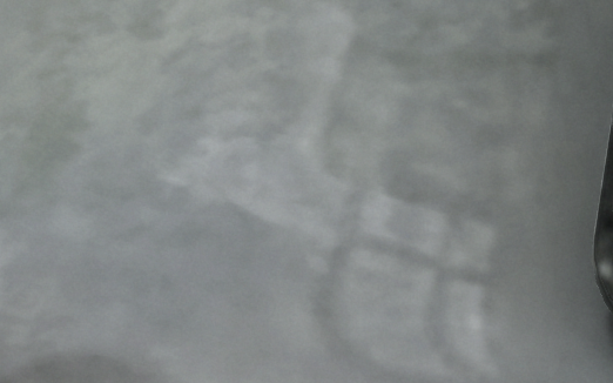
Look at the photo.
Question: depth of point 282,61
(A) 404 millimeters (B) 193 millimeters (C) 845 millimeters
Answer: A

Question: How far from the camera would you say point 91,20 is?
(A) 412 millimeters (B) 870 millimeters
Answer: A

Question: Tell me the distance between the camera and point 41,169.
(A) 1662 millimeters (B) 793 millimeters (C) 181 millimeters (D) 379 millimeters
Answer: D

Question: Checking: how far is point 282,61 from point 91,194?
(A) 78 millimeters (B) 9 millimeters (C) 19 millimeters (D) 38 millimeters
Answer: A

Question: What depth would a depth sensor at the camera report for point 339,220?
(A) 370 millimeters (B) 198 millimeters
Answer: A

